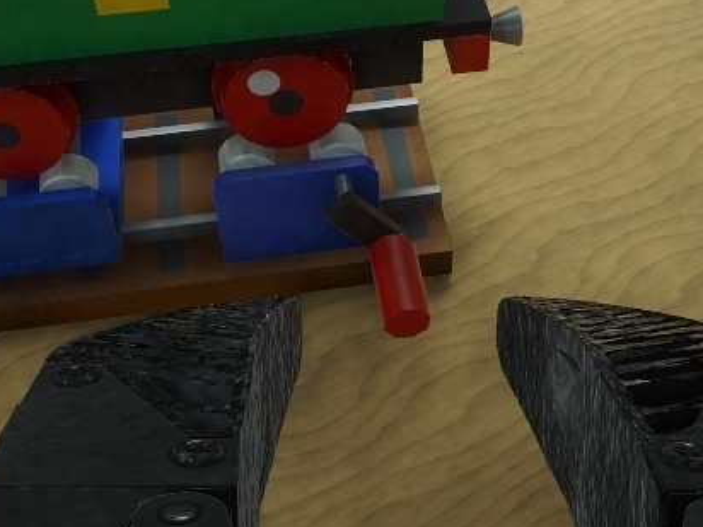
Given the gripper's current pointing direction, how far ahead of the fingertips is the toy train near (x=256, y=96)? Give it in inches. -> About 3 inches
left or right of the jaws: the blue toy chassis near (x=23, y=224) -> Left
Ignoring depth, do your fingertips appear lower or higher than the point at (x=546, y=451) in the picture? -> Higher
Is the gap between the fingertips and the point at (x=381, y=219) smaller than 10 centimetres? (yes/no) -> Yes
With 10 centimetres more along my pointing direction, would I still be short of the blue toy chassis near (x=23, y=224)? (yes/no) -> No
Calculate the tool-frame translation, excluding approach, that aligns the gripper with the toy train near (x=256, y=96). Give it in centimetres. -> 3 centimetres left and 3 centimetres up
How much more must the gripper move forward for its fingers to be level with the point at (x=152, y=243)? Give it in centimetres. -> About 10 centimetres
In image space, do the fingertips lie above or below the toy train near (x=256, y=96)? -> Below
